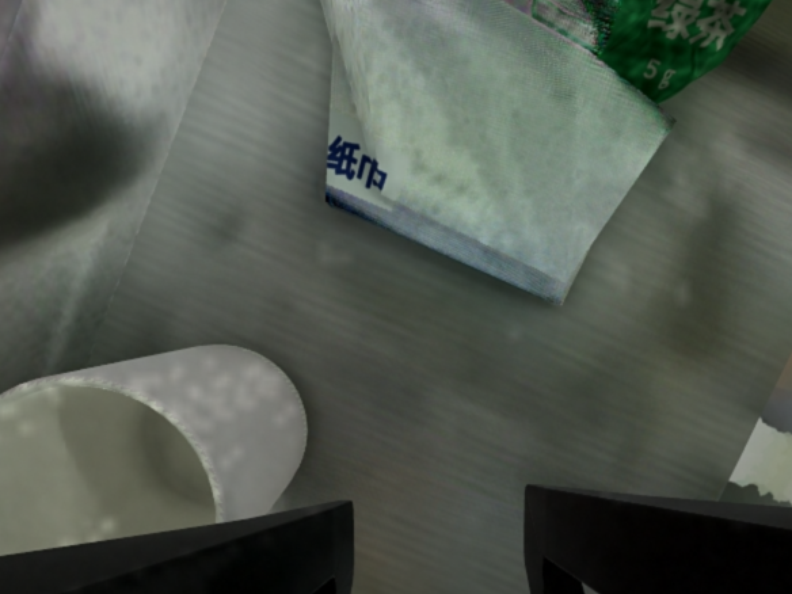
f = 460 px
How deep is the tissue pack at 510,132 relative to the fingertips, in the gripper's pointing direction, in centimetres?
10.6 cm

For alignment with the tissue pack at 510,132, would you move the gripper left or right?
Right

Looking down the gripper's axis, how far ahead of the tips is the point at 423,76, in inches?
4.0 in

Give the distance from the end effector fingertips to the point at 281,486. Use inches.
4.8 in

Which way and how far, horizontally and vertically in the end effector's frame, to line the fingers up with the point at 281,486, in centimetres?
Left 6.4 cm; down 3.5 cm

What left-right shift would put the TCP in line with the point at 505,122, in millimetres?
Right 26 mm

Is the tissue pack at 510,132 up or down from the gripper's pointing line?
Up

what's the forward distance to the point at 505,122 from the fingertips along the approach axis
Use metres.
0.105 m

